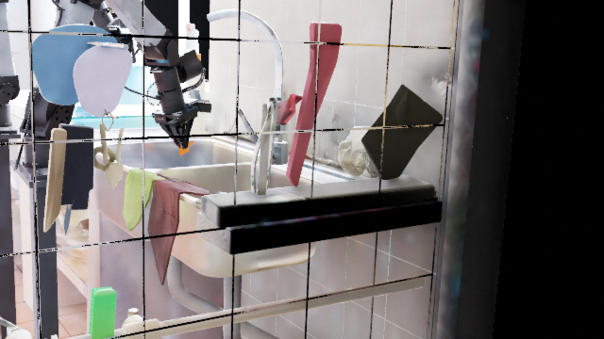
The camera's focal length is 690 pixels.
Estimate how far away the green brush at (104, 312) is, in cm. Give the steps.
Real size ~ 3.5 cm
Opposite edges: (90, 312), (114, 313)
Size in the image = sqrt((114 - 90)**2 + (313 - 312)**2) = 24 px
Distance from the camera = focal length * real size / size in the image = 690 * 3.5 / 24 = 100.6 cm
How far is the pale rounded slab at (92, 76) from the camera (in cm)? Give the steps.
Real size ~ 8.0 cm
Opposite edges: (73, 70), (124, 87)
Size in the image = sqrt((124 - 73)**2 + (87 - 70)**2) = 54 px
Distance from the camera = focal length * real size / size in the image = 690 * 8.0 / 54 = 102.2 cm
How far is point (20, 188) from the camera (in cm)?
264.5
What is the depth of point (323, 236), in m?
1.177
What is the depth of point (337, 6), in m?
1.563
